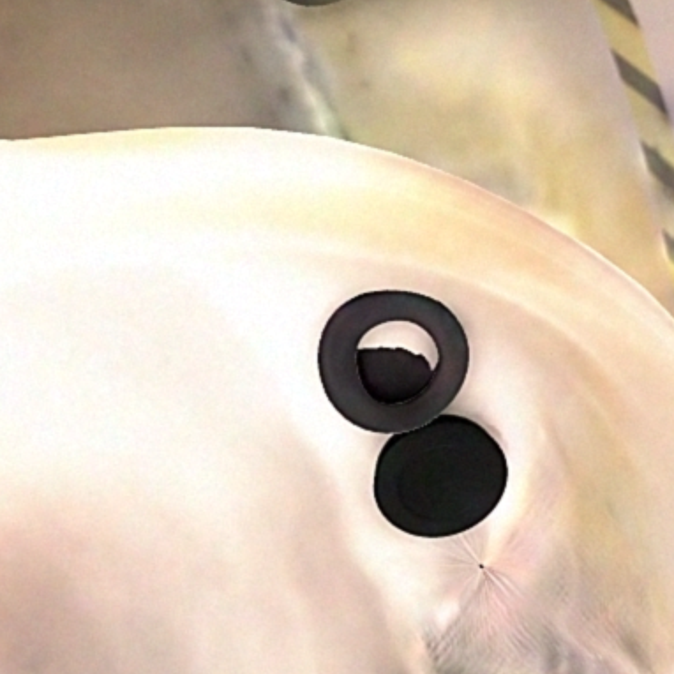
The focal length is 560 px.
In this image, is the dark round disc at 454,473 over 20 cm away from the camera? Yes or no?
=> yes
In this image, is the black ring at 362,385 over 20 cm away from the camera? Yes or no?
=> yes
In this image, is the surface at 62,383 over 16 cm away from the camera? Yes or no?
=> yes
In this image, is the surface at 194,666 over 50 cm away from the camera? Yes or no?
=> no
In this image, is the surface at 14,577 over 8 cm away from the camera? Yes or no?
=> yes
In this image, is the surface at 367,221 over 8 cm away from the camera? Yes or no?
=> yes
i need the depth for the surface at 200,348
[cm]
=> 33.8 cm
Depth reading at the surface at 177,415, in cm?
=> 31.8 cm
